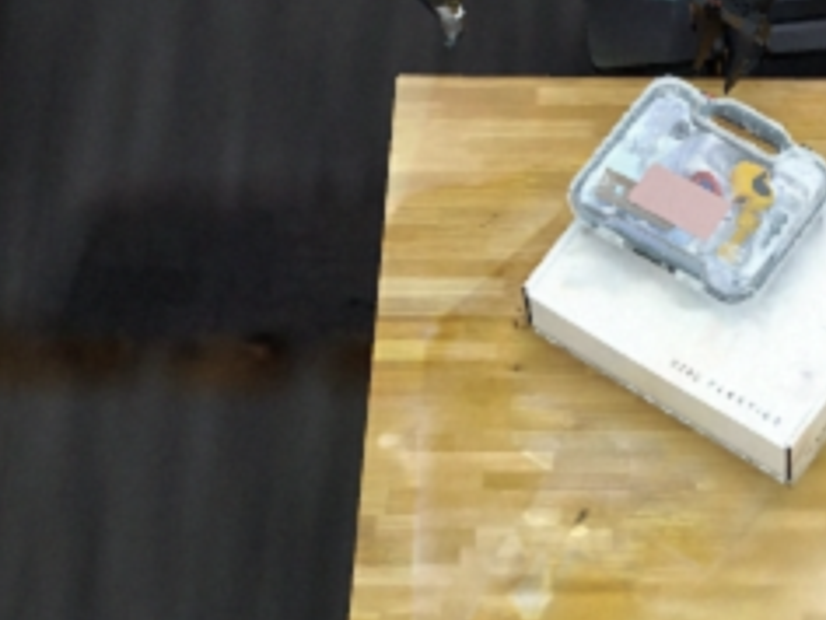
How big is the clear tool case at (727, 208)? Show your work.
True size: about 28.1 cm
Opposite edges: (616, 125), (789, 255)
Apparent size = sqrt((789 - 616)^2 + (255 - 125)^2) = 216 px
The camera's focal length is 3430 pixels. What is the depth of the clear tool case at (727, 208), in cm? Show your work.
Depth = focal length * true size / apparent size = 3430 * 28.1 / 216 = 446.2 cm
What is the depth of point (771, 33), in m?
4.643
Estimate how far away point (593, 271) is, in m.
4.390
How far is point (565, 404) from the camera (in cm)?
444.5
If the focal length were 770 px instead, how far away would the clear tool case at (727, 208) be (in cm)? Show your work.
Depth = focal length * true size / apparent size = 770 * 28.1 / 216 = 100.2 cm
